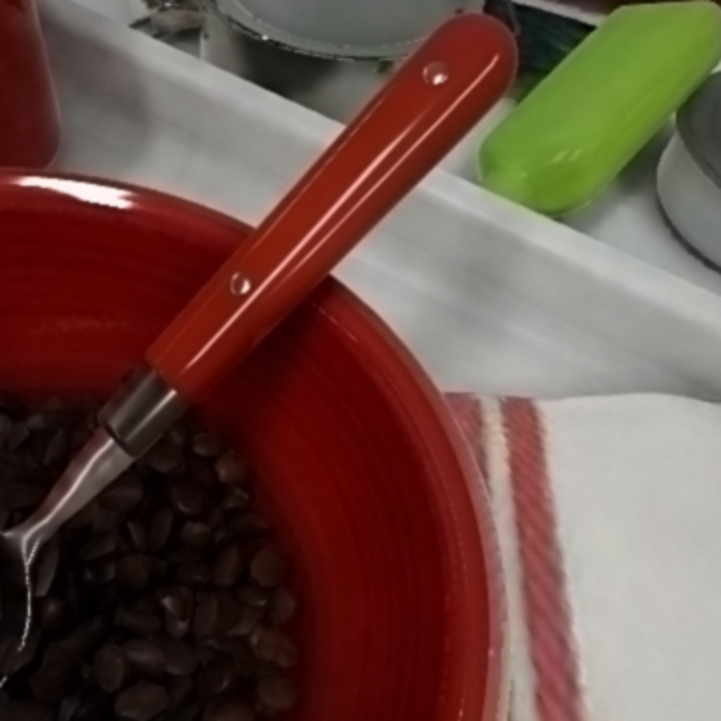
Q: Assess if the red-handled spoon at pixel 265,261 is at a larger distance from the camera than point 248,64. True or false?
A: False
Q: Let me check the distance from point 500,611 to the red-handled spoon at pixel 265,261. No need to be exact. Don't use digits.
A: Seven centimetres
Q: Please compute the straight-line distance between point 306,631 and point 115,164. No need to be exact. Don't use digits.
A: Seventeen centimetres
